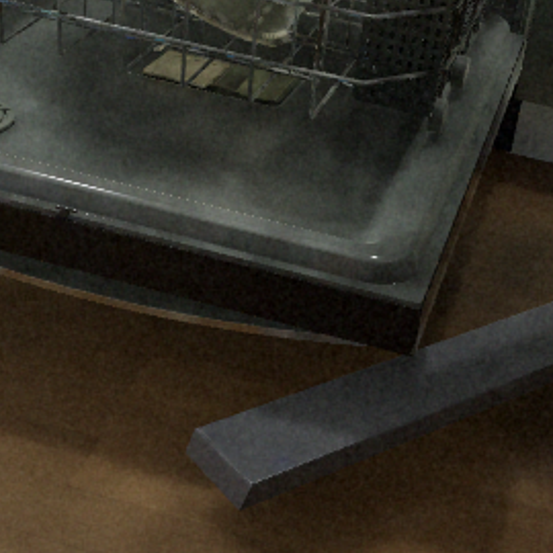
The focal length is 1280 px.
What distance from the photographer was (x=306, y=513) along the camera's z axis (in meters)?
1.088

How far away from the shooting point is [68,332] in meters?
1.268

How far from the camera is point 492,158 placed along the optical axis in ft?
5.503

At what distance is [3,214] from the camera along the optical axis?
1068mm

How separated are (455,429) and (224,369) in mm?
228

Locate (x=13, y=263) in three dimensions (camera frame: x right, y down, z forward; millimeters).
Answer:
(-230, -12, 1159)

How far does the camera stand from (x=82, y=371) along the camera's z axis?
4.002ft

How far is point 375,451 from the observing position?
42.31 inches

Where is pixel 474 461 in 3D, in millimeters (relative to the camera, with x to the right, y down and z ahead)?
(180, 169, 1162)

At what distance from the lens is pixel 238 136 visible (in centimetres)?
122.3

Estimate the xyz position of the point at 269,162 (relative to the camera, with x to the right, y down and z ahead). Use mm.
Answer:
(-6, -105, 1185)

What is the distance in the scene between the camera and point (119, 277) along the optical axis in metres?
1.065

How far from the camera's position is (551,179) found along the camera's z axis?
1646mm
